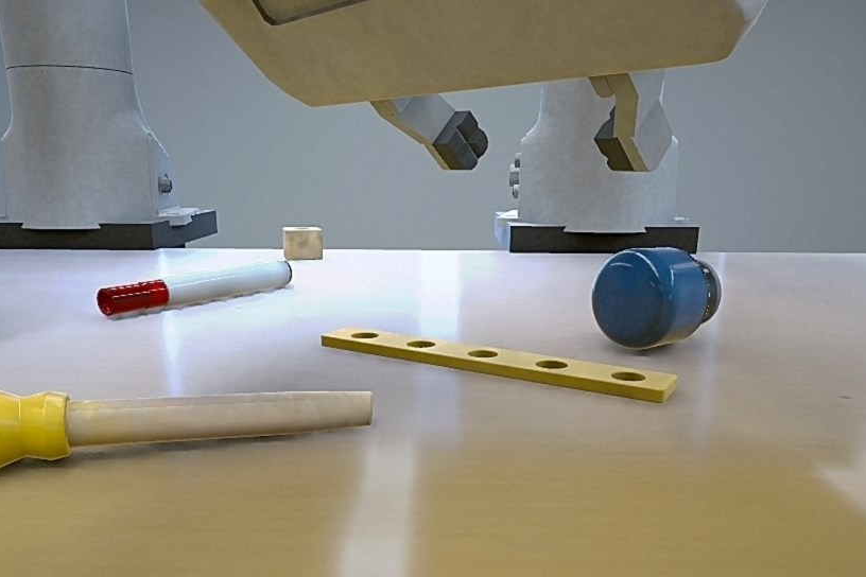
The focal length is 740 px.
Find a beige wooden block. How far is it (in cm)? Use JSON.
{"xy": [306, 247], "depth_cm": 61.8}
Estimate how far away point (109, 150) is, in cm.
68.1
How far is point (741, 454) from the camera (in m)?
0.209
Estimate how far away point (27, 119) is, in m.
0.663
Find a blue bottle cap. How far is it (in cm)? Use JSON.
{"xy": [648, 303], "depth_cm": 30.5}
